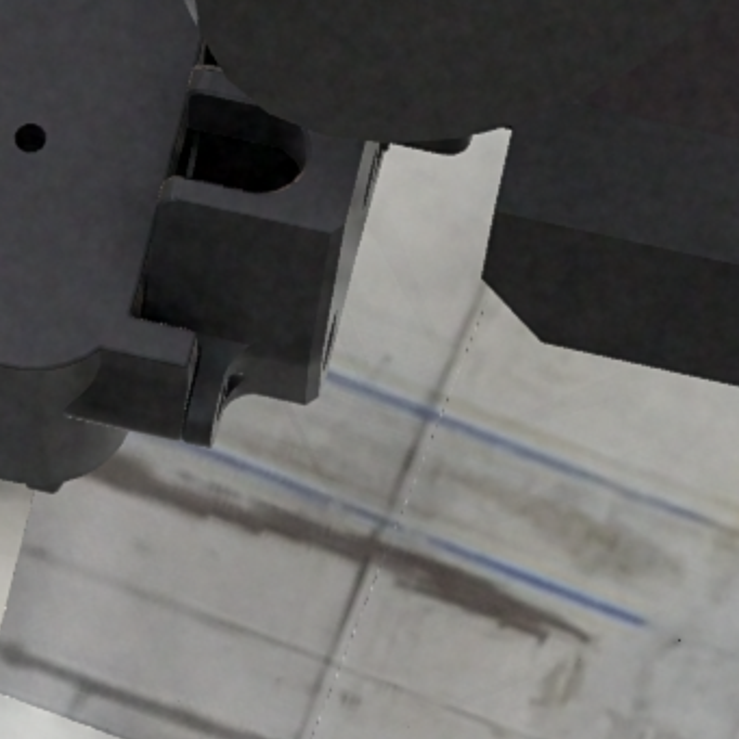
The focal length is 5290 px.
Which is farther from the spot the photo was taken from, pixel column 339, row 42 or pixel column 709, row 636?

Pixel column 709, row 636

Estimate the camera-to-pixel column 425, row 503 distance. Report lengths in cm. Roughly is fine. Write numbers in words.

Sixty-nine centimetres

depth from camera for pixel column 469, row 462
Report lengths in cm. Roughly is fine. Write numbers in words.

Sixty-nine centimetres

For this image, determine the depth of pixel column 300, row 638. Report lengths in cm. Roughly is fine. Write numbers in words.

Sixty-nine centimetres

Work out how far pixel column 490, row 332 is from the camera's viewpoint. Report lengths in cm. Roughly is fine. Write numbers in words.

Seventy centimetres

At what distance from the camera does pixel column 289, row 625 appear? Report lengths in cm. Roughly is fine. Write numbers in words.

Sixty-nine centimetres

